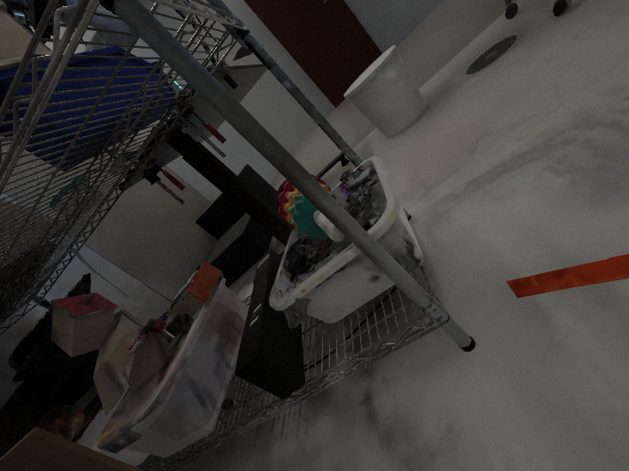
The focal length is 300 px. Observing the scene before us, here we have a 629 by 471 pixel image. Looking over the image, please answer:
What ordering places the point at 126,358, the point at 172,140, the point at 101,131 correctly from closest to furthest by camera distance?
the point at 101,131 < the point at 126,358 < the point at 172,140

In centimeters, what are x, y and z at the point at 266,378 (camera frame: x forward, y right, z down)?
(57.0, -9.0, 27.3)

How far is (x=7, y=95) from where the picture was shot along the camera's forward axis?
0.34m

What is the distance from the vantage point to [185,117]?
1021 mm

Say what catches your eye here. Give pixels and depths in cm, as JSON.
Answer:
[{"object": "white bucket", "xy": [385, 86], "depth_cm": 143.4}, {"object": "box", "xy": [77, 334], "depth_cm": 67.9}]

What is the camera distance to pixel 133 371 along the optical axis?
79.8 cm

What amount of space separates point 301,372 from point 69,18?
4.748 feet

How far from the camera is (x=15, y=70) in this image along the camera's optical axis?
1.674ft

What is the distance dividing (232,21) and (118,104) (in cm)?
30.1

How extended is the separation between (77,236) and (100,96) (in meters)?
0.75

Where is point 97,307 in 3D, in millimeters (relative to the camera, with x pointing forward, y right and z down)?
(716, -510, 171)

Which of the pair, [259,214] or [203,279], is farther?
[259,214]

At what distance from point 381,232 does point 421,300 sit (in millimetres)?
123

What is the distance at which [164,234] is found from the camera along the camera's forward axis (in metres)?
2.09

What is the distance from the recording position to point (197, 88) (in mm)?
334

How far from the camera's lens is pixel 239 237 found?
1837 millimetres

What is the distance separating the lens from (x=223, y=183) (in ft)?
4.02

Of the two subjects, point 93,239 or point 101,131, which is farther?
point 93,239
